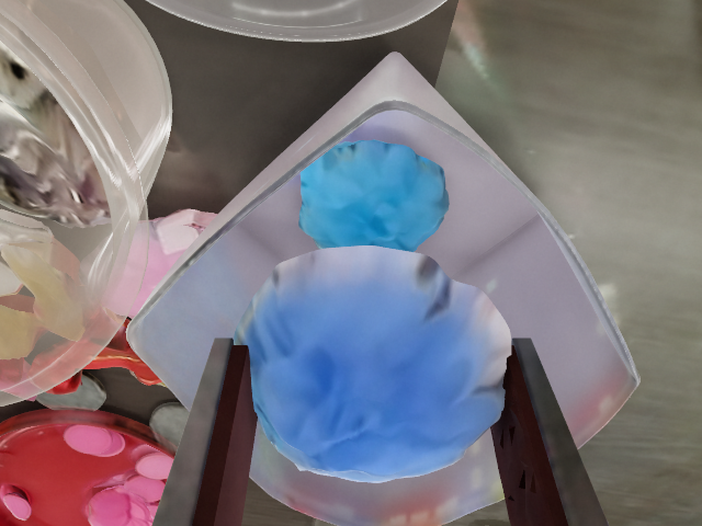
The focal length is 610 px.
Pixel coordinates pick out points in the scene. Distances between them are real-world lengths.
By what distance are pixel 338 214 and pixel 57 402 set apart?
150 mm

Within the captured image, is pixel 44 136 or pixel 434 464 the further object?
pixel 44 136

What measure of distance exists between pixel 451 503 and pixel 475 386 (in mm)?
50

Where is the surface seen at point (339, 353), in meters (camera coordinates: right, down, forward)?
(-0.002, 0.016, 0.109)

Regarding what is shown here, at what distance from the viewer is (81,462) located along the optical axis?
273 mm

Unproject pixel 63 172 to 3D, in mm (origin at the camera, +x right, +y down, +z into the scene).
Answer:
(-84, -27, 180)

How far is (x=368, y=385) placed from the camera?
0.367 feet

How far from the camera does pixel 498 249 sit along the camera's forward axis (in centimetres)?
20.7

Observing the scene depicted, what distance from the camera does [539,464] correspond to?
0.312 ft

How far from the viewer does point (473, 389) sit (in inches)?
4.37

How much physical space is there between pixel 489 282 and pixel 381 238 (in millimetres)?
38

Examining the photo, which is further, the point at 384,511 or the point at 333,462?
the point at 384,511

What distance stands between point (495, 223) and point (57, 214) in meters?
0.141

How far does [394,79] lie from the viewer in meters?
0.130

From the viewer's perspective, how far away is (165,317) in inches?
5.95

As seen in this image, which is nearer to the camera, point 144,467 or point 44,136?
point 44,136

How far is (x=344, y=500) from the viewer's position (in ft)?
0.519
